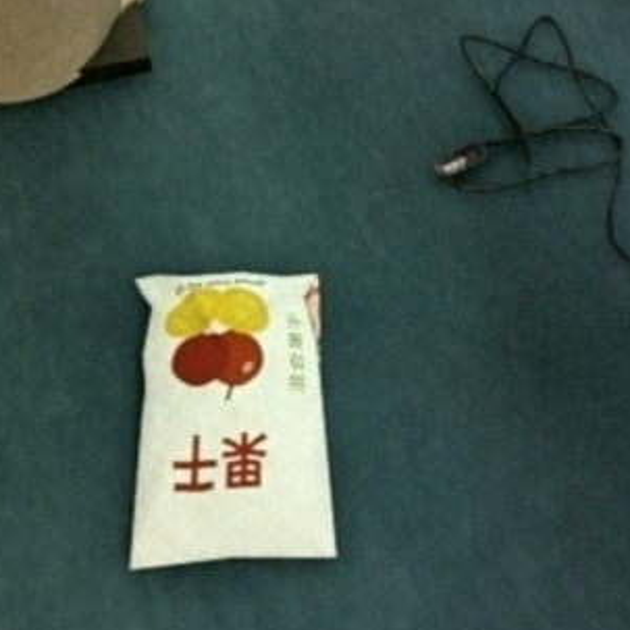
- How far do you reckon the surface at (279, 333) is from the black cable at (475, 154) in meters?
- approx. 0.178 m
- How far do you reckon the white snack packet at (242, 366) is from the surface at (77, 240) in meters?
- approx. 0.147 m
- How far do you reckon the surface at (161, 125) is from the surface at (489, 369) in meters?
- approx. 0.261 m
